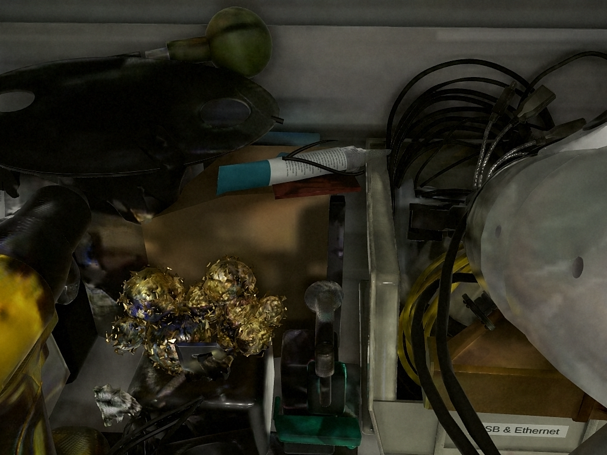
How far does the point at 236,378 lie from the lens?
1.388 ft

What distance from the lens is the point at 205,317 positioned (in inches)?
16.25

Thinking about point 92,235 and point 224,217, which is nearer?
point 224,217

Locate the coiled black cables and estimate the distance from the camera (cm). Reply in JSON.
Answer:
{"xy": [401, 128], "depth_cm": 50.7}

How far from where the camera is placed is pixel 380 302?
1.216 feet

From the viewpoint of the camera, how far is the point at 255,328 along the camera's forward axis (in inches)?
15.59

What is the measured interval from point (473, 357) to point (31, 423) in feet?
0.818

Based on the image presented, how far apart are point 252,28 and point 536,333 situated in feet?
1.209

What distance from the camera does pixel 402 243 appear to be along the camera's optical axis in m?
0.508

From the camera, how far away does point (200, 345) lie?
0.393 metres

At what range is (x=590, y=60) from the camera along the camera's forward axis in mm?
503

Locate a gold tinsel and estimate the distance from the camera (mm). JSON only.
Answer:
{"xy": [184, 336], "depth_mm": 402}

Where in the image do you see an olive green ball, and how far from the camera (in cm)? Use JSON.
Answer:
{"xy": [227, 42], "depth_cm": 46.4}

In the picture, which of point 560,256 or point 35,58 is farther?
point 35,58

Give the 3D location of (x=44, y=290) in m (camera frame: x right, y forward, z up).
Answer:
(-0.139, 0.301, -0.033)

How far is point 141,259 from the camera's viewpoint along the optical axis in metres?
0.498

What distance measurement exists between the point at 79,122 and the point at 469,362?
0.325 meters

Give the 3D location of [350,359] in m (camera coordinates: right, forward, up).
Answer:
(0.045, 0.539, -0.127)

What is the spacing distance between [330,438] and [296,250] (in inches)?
5.95

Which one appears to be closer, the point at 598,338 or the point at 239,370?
the point at 598,338
